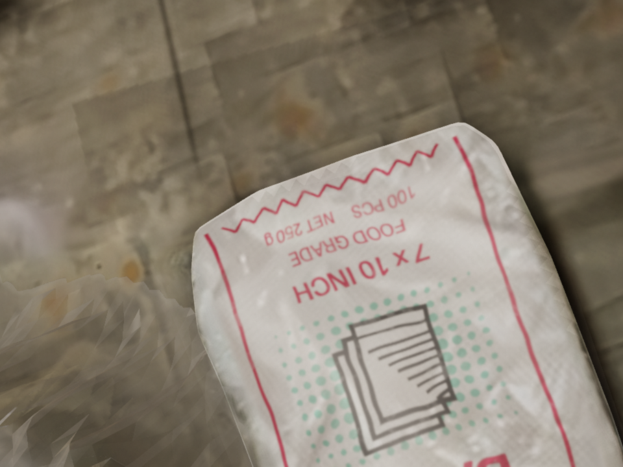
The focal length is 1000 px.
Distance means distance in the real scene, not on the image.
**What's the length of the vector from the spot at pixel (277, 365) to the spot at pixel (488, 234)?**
My estimate is 11.9 cm.

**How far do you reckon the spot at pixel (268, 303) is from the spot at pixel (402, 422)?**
I get 8.6 cm.

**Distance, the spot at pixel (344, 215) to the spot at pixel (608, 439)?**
About 16.2 cm, straight-line.

